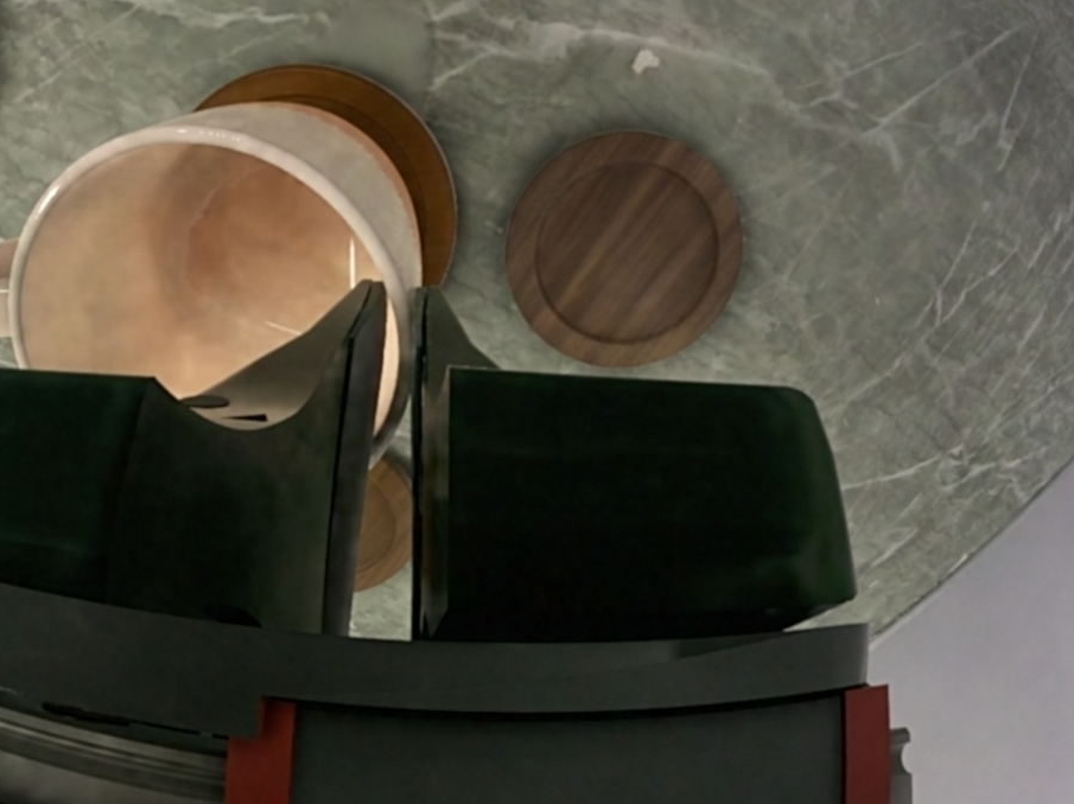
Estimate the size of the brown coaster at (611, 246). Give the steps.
Real span ~ 9.0 cm
Opposite edges: (537, 334), (709, 162)
Span in the image = sqrt((709 - 537)**2 + (334 - 162)**2) = 243 px
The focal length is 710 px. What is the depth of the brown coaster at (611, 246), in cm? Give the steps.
Distance from the camera = focal length * real span / span in the image = 710 * 9.0 / 243 = 26.3 cm
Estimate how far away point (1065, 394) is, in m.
0.277
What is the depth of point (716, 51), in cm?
22.9
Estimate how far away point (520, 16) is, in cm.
22.8
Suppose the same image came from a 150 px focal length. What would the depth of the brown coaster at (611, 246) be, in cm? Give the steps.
Distance from the camera = focal length * real span / span in the image = 150 * 9.0 / 243 = 5.6 cm
